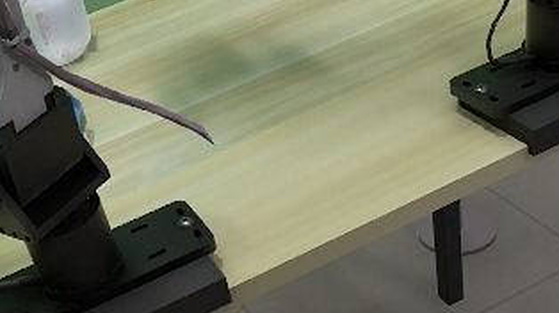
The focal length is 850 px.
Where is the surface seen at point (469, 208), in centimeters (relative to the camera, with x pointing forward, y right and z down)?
(182.0, 39.6, 11.2)

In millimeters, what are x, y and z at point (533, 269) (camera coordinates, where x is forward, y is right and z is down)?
(1656, 482, 217)

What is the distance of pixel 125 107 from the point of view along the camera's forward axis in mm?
895

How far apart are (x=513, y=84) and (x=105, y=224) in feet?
1.22

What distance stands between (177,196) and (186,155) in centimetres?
6.5

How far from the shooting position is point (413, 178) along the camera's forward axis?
707 mm

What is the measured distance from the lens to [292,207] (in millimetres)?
701

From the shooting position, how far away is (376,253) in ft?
5.79

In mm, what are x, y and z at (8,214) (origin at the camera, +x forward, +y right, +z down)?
(555, -181, 38)

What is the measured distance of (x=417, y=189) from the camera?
27.33 inches

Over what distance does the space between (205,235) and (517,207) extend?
1.30 metres

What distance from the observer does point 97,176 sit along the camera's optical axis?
60.2cm

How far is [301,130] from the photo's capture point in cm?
79.8

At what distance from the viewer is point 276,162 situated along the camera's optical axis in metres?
0.76

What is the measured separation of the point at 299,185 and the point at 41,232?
24.1 centimetres

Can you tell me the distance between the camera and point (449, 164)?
71.5cm

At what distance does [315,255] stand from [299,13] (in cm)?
43.1
